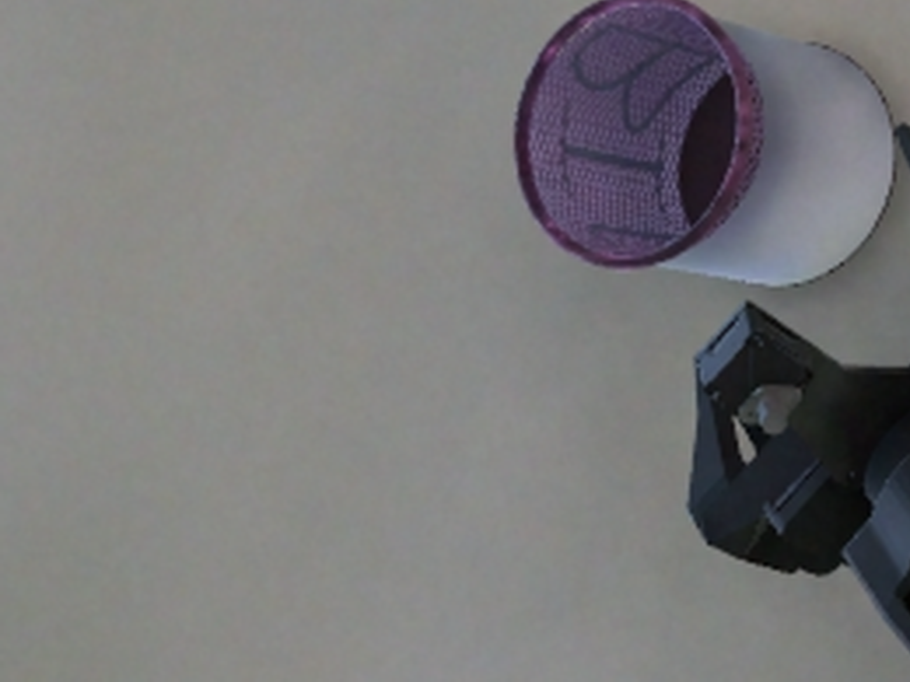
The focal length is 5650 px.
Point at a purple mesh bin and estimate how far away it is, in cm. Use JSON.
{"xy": [775, 155], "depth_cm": 181.7}
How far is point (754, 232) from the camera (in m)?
1.828
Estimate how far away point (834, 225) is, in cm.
186.0
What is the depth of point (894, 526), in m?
1.729
